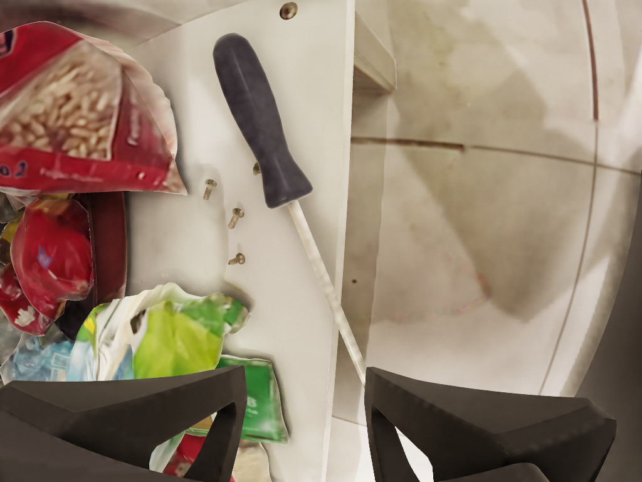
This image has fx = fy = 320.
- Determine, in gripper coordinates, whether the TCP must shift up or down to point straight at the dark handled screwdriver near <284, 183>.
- Up.
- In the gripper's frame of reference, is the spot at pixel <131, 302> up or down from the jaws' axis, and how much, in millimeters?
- Down by 15 millimeters.
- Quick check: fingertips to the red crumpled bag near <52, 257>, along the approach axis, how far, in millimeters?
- Approx. 126 millimeters.
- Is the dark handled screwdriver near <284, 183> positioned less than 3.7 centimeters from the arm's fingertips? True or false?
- False.
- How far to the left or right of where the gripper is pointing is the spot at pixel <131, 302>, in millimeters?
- Left by 151 millimeters.
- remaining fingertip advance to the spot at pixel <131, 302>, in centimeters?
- Approx. 12.8 centimeters.
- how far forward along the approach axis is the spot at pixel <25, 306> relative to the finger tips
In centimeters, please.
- Approx. 14.8 centimeters.
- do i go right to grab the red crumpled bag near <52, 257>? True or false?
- False.
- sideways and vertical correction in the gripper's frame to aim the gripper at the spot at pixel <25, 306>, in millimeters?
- Left by 339 millimeters / down by 42 millimeters.
